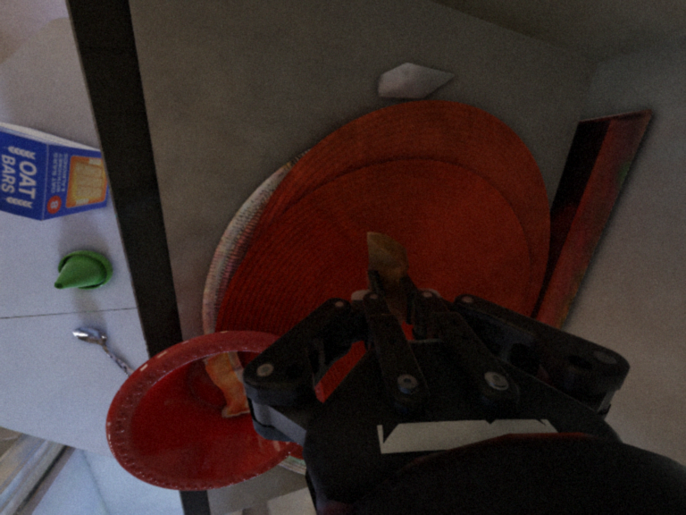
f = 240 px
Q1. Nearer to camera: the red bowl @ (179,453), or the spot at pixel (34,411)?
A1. The red bowl @ (179,453)

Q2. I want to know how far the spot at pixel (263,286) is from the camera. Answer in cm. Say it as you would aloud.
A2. Twenty centimetres

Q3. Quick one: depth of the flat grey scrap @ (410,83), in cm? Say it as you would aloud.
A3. Twenty-one centimetres

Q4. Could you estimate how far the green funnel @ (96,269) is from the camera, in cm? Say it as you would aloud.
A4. Forty-one centimetres

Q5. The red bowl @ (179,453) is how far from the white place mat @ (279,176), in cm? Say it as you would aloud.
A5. Twenty-four centimetres

